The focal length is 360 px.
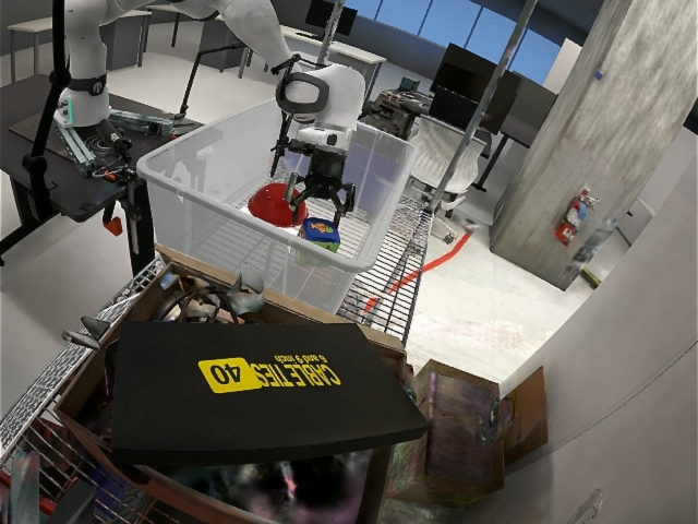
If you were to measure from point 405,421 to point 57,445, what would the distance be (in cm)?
74.0

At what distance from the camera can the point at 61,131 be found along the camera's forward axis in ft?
2.446

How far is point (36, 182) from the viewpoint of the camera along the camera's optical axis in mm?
576

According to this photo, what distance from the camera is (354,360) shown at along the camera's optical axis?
339mm

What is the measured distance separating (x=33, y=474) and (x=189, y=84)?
1.175 metres

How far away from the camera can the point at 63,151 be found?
2.450 ft

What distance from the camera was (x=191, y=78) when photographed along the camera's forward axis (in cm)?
101.2

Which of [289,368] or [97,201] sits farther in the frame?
[97,201]

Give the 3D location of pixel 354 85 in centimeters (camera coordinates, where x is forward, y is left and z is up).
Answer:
(65.2, -1.2, 34.8)

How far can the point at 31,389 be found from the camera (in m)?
0.370

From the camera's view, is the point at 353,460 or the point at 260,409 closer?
the point at 260,409

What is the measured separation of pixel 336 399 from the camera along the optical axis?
0.925 ft

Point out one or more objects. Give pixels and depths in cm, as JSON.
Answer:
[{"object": "black box", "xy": [289, 386], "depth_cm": 27.7}]

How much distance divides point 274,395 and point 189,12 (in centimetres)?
83.9

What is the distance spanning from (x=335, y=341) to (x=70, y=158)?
89.6 cm

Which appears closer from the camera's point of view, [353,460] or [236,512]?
[236,512]

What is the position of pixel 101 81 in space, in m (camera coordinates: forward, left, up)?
(0.756, 0.696, 0.509)

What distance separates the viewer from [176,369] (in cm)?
24.7
